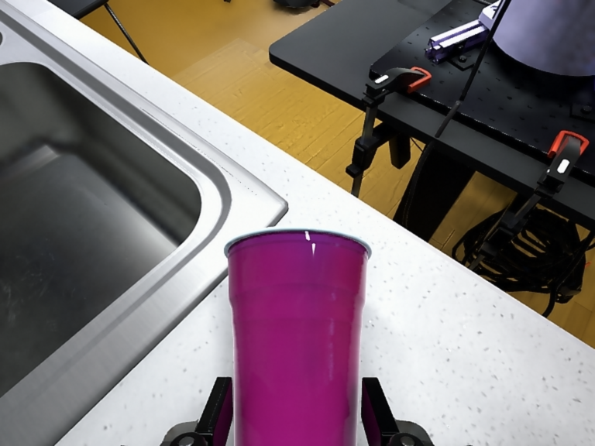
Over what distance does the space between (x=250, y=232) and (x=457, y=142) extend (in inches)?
12.19

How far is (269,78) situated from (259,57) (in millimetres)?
200

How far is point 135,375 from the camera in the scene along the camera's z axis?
21.7 cm

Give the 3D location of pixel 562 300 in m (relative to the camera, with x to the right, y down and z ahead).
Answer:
(0.382, 0.111, 0.487)

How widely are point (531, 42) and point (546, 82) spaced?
7.1 centimetres

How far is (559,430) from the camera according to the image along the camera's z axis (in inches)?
7.93

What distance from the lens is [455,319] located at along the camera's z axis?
0.24 meters

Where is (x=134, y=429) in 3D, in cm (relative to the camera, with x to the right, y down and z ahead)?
(-9.7, 12.3, 20.2)

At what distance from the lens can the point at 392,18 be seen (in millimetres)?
530

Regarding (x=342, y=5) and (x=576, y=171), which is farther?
(x=342, y=5)

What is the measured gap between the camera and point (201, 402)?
20.9 cm

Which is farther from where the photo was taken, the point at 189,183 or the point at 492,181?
the point at 492,181

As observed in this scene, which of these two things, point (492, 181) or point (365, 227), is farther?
point (492, 181)

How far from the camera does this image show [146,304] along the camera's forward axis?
236mm

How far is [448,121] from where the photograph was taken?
0.38 meters

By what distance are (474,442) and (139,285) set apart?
0.24m

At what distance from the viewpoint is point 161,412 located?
20.6 cm
